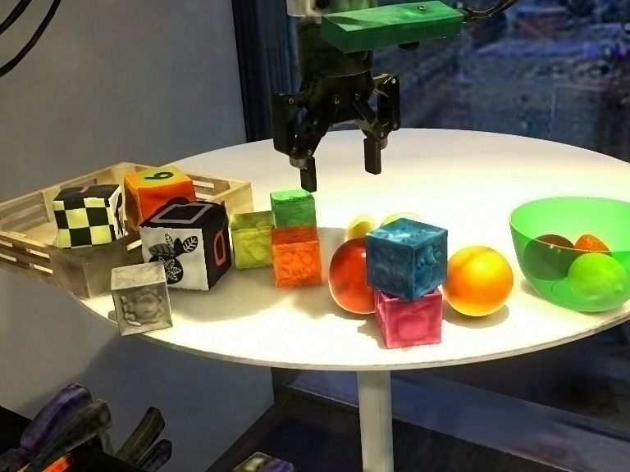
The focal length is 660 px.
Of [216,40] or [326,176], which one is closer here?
[326,176]

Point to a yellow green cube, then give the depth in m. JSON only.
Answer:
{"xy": [248, 255], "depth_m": 0.799}

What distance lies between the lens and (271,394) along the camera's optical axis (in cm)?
227.4

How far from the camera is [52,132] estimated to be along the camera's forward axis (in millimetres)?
1370

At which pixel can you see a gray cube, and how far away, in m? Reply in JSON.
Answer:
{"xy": [150, 291], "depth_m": 0.660}

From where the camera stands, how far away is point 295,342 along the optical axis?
25.10 inches

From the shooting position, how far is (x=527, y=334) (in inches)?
24.53

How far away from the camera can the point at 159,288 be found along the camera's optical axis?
2.175 ft

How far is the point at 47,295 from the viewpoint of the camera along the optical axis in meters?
1.420

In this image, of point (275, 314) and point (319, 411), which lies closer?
point (275, 314)

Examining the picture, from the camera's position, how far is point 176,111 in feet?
5.497

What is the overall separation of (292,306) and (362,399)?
1.599 ft

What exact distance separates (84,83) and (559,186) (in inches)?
39.43

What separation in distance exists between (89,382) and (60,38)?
78.3cm

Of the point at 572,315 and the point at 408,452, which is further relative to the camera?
the point at 408,452

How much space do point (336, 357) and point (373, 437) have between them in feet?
1.979

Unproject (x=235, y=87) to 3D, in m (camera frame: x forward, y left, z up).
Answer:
(1.861, 0.227, 0.422)

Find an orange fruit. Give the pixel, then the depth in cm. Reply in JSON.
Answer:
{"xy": [491, 279], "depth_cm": 61.9}

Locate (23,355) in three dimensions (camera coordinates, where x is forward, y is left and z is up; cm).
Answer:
(138.9, 61.7, -25.3)

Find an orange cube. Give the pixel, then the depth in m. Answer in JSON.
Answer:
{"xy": [294, 247], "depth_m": 0.734}

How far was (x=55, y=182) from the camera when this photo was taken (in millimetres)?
1395

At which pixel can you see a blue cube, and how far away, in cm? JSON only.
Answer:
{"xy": [409, 247], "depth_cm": 56.6}

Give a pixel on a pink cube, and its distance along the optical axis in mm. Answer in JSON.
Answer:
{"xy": [414, 324], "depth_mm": 607}
